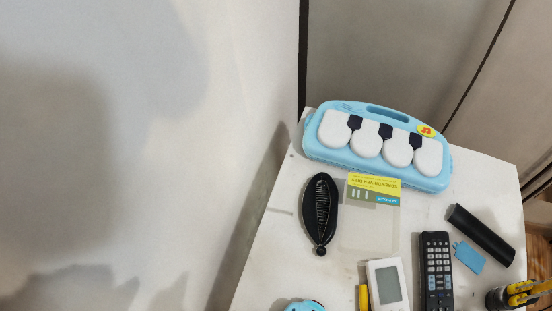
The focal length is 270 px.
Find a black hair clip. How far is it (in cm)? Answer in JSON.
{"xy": [309, 193], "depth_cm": 40.0}
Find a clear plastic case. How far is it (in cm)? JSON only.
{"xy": [369, 215], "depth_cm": 35.7}
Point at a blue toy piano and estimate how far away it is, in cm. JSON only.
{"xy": [342, 122], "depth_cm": 44.1}
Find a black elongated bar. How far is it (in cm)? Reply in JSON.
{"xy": [474, 225], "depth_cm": 37.0}
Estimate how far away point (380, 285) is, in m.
0.323
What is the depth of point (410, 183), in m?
0.407
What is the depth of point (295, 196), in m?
0.413
